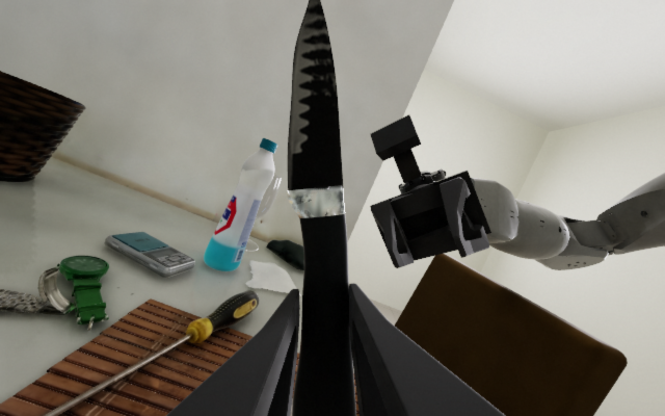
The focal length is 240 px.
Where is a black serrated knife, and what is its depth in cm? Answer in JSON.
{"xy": [311, 103], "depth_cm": 10.3}
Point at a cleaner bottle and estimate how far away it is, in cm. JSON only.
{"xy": [234, 239], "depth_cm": 44.9}
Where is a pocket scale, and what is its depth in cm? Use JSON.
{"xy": [139, 250], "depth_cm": 37.4}
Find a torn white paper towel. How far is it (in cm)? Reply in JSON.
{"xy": [265, 271], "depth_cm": 51.3}
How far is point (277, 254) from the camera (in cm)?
66.0
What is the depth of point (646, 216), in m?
0.423
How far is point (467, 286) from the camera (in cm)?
55.1
